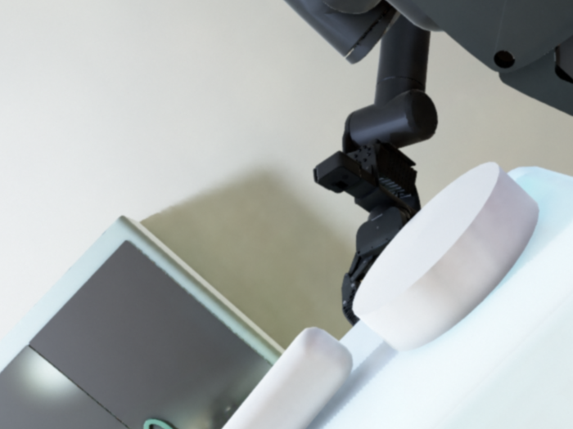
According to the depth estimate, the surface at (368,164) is 88.1 cm from the camera.
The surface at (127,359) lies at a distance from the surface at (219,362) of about 17.4 cm.
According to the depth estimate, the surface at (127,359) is 128.7 cm from the camera.
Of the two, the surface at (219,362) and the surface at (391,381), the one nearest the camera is the surface at (391,381).
